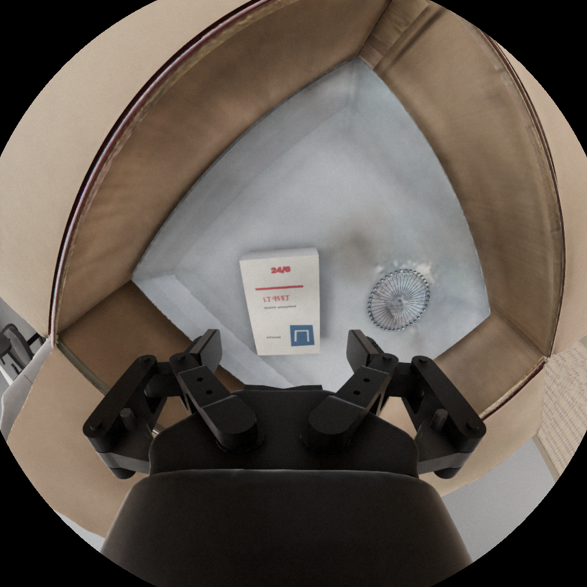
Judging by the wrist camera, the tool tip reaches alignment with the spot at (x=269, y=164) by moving up.
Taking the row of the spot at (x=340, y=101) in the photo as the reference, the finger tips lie below it.
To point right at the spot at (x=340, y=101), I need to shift 5cm to the right and 19cm up.
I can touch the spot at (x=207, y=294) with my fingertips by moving 8cm to the left, 1cm up and 8cm forward.
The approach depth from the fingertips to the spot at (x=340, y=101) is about 3cm.
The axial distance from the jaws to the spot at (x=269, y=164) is 5cm.
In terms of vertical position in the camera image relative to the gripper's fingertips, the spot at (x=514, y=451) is further down.
